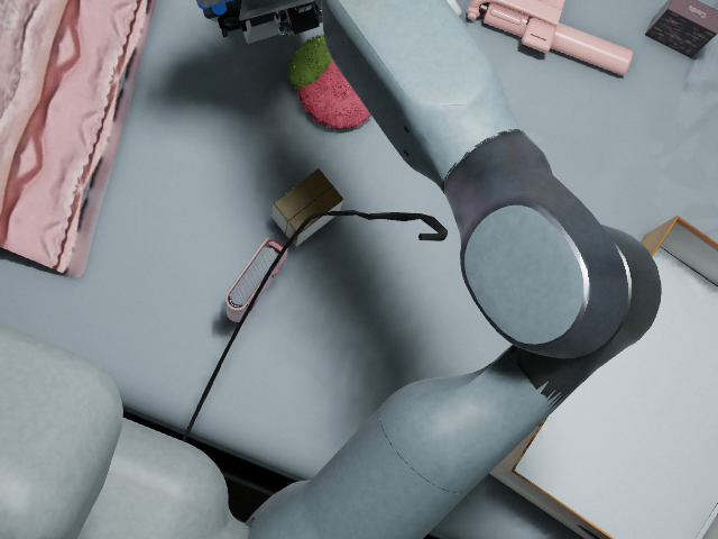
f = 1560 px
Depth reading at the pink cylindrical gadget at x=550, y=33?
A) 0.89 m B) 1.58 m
B) 1.58 m
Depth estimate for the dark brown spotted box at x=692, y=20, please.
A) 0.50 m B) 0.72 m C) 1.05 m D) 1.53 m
D) 1.53 m
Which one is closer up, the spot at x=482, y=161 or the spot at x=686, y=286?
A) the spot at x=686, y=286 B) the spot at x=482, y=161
B) the spot at x=482, y=161
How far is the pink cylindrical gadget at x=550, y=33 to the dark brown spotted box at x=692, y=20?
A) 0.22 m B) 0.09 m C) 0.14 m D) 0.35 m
C) 0.14 m
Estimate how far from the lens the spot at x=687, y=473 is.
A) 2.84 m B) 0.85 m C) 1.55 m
C) 1.55 m
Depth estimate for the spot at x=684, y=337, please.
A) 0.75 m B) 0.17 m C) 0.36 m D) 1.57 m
D) 1.57 m
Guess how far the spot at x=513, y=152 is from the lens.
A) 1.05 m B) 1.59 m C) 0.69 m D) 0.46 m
A) 1.05 m
